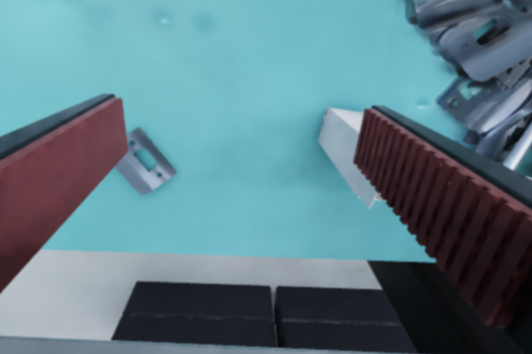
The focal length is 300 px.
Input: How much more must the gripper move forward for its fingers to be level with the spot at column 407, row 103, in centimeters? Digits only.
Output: 15.4
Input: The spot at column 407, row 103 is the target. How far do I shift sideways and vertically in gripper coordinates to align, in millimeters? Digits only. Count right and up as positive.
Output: +152, -30
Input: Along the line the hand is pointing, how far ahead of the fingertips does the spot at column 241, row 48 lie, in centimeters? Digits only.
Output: 15.7
